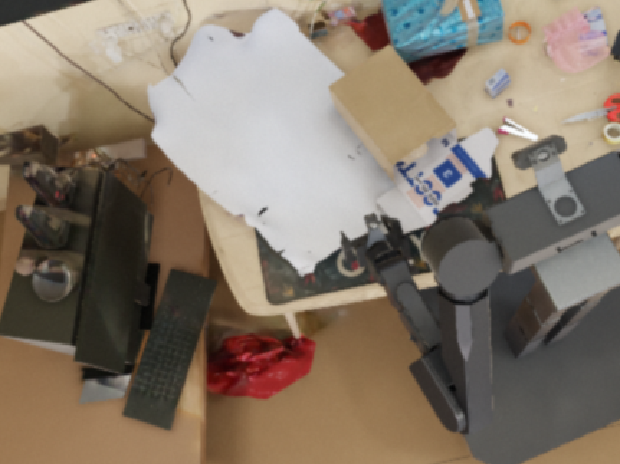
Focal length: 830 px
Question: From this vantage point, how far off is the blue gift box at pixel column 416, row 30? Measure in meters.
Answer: 2.06 m

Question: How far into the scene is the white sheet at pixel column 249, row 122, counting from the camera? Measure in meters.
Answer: 2.17 m

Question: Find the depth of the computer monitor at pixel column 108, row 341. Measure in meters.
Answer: 2.12 m

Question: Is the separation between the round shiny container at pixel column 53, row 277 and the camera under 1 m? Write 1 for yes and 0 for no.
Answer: 0

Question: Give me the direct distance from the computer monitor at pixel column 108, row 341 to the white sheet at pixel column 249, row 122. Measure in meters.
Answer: 0.67 m

